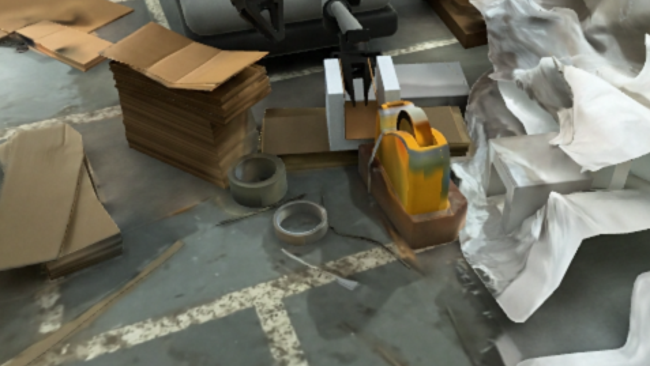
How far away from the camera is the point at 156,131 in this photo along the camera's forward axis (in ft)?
3.908

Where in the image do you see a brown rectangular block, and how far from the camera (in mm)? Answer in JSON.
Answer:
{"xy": [410, 227], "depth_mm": 981}

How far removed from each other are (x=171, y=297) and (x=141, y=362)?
0.386ft

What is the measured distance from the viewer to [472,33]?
1.514 m

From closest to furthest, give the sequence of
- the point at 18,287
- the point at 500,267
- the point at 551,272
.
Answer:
1. the point at 551,272
2. the point at 500,267
3. the point at 18,287

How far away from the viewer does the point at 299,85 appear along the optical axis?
4.710ft

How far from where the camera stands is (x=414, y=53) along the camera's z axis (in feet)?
5.018

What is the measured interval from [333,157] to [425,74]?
357mm

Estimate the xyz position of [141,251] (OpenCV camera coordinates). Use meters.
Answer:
(-0.301, 0.112, 1.038)

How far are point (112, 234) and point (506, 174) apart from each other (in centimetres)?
62.8

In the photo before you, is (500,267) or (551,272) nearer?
(551,272)

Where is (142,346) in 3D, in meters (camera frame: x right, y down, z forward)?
(-0.257, 0.231, 0.887)

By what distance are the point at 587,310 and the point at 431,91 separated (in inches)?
23.96

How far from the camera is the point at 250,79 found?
1.069 meters

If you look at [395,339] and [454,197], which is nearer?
[395,339]

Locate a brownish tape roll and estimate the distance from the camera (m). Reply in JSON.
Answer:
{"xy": [244, 189], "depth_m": 1.082}

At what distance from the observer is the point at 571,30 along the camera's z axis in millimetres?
1203

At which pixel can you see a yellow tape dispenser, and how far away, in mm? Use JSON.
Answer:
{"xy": [417, 166], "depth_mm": 917}

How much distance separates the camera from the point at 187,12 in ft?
4.390

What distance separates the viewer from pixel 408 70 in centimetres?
140.9

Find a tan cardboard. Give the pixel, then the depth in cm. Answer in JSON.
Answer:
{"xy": [33, 222], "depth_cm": 103.7}
